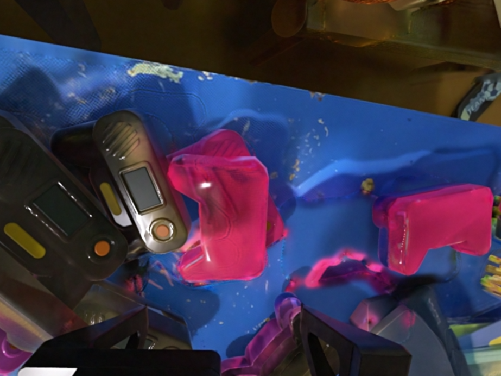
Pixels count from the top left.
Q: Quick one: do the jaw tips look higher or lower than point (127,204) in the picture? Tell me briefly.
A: The jaw tips are lower in the picture.
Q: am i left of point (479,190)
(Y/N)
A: Y
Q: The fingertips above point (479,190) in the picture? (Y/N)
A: N.
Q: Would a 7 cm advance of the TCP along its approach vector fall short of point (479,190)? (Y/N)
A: Y
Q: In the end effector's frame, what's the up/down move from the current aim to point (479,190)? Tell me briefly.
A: Moving 5.6 cm up aligns it.
